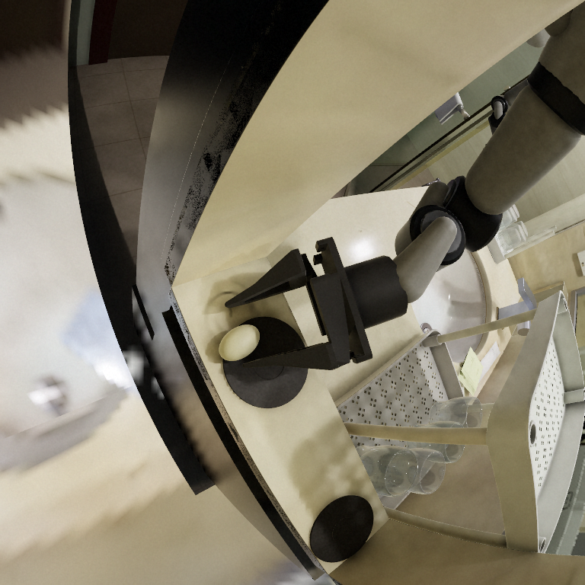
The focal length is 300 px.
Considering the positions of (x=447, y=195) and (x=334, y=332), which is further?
(x=447, y=195)

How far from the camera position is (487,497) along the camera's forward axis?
0.299 meters

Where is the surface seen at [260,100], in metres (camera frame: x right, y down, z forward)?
(-0.011, -0.064, 0.087)

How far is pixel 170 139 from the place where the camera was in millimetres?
189

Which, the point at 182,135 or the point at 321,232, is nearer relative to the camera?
the point at 182,135

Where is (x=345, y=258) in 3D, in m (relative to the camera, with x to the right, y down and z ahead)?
(0.088, -0.056, 0.491)

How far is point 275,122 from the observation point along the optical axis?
0.102 metres

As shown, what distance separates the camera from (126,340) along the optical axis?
3.120ft

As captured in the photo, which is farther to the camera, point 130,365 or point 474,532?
point 130,365

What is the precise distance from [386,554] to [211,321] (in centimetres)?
32.9

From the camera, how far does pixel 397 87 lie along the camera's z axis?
0.341 ft

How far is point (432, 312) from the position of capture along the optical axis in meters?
0.822

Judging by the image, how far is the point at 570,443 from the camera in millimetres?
249

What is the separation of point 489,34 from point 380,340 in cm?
45.1

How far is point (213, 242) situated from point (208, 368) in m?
0.119

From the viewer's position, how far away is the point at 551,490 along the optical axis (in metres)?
0.206

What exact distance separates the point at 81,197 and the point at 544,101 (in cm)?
137.1
